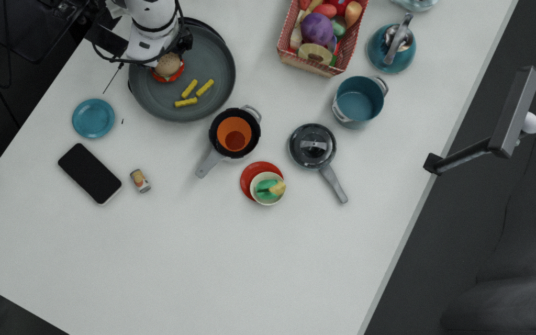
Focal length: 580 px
Please report the distance between the lens and the teal kettle located at 389,59. Round it. Spell it out. One hundred forty-one centimetres
16 centimetres of clearance, enough for the teal pot located at 369,94? True or false? True
The black smartphone — how long is it? Round it. Spell it out. Fifteen centimetres
How far do you reckon the small teal plate located at 99,120 is from the black smartphone located at 90,181? Round it. Spell it out. Fifteen centimetres
Jaw opening for the small teal plate located at 99,120? Round it. Spell it out. Ten centimetres
Grasp planning: width of the black smartphone? Round it. Spell it out. Seven centimetres
